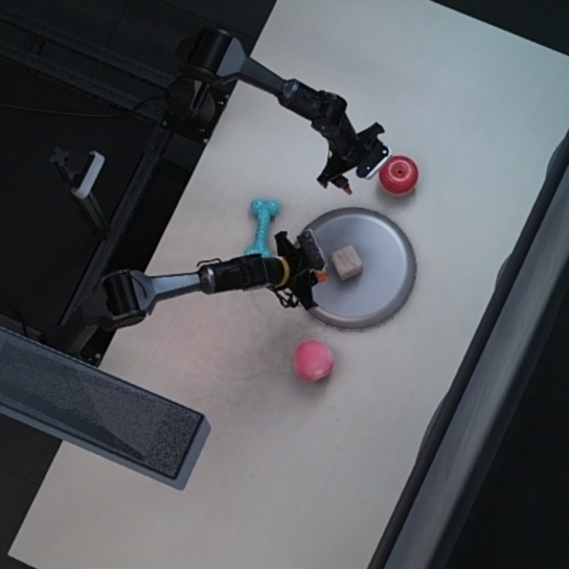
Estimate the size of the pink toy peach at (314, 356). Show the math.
Actual span: about 8.0 cm
Edges: (314, 340), (314, 380)
Span in pixels = 380 - 340 = 40 px
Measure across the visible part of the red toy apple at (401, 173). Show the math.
Actual span: about 7.9 cm
Edges: (385, 190), (413, 162)
Span in pixels = sqrt((413 - 385)^2 + (190 - 162)^2) = 40 px
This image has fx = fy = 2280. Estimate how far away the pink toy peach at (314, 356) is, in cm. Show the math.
Distance from the camera = focal length * actual span / span in pixels = 2280 * 8.0 / 40 = 456.0 cm
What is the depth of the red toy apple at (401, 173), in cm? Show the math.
Distance from the camera = focal length * actual span / span in pixels = 2280 * 7.9 / 40 = 450.3 cm
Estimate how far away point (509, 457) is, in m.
5.23
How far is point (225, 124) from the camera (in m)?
4.71
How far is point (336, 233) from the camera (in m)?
4.61
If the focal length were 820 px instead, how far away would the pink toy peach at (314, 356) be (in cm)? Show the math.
Distance from the camera = focal length * actual span / span in pixels = 820 * 8.0 / 40 = 164.0 cm
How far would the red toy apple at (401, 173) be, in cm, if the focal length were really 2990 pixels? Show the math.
Distance from the camera = focal length * actual span / span in pixels = 2990 * 7.9 / 40 = 590.5 cm
